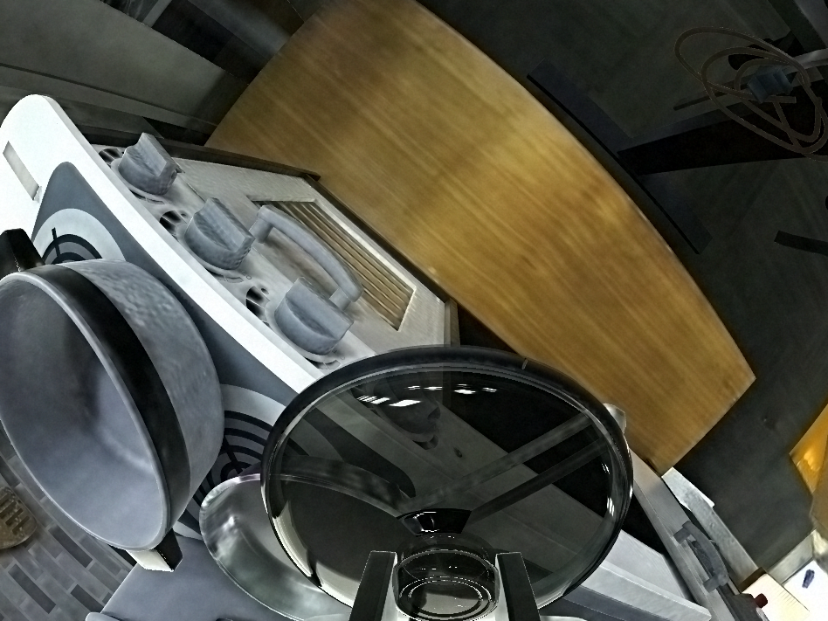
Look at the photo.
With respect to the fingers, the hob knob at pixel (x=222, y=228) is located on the left.
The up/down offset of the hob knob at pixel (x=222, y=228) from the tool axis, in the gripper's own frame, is 12.0 cm up.
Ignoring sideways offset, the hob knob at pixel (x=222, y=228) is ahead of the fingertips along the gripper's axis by 9.4 cm.
